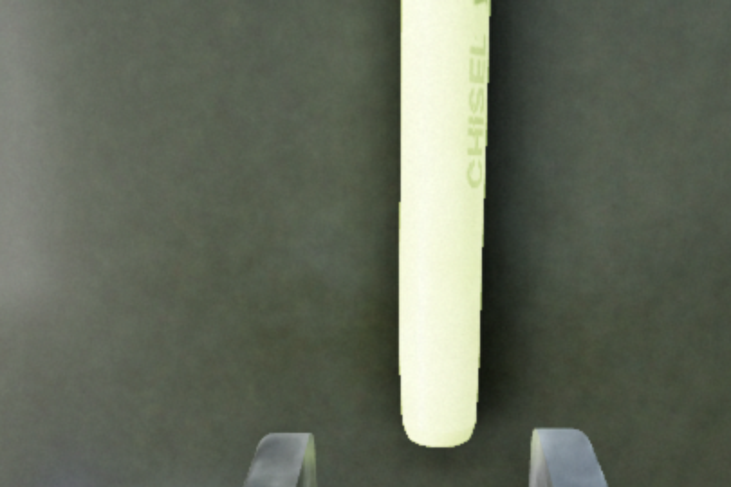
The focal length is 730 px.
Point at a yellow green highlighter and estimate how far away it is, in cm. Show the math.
Pixel: (441, 284)
Edges: (400, 222), (483, 224)
Apparent size = √((483 − 400)² + (224 − 222)²) = 83 px
Real size ≈ 1.3 cm
Depth = focal length × real size ÷ apparent size = 730 × 1.3 ÷ 83 = 11.4 cm
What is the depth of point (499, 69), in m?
0.124
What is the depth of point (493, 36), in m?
0.123
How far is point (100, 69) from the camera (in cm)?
12.5
